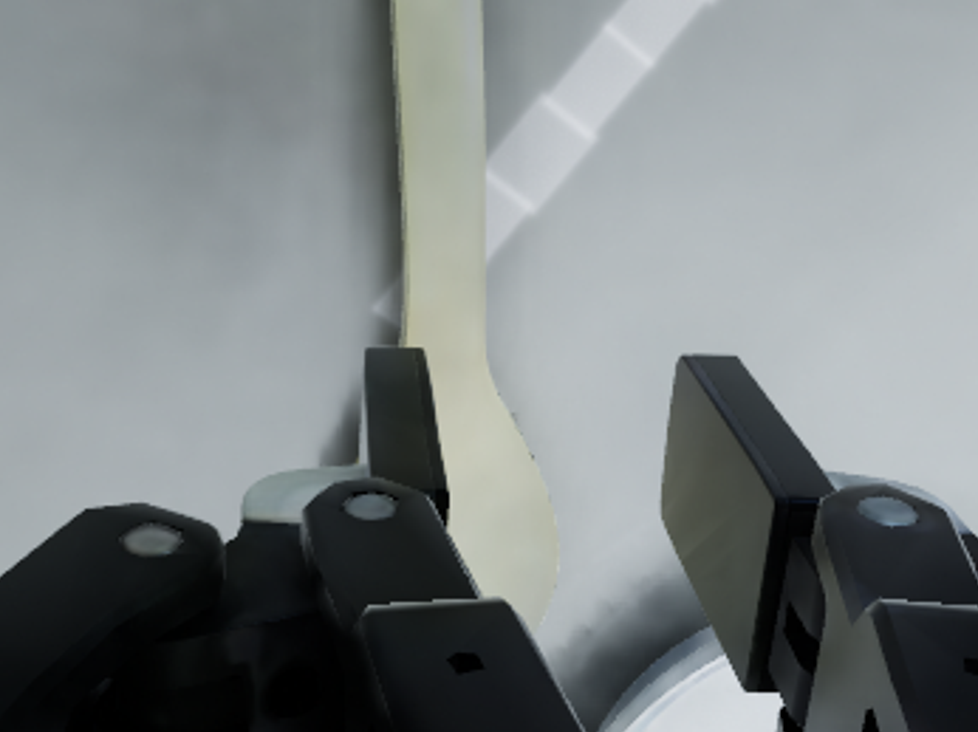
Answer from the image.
In this picture, how far from the camera is the cream utensil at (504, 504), in cm? Round it. Number only.
22

Would you say the surface at (643, 719) is left or right of the gripper?
right

How much more must the gripper move forward for its fingers to be level with the surface at (643, 719), in cm? Round it. Number only.
4

up or down in the picture so the gripper points at the cream utensil
down

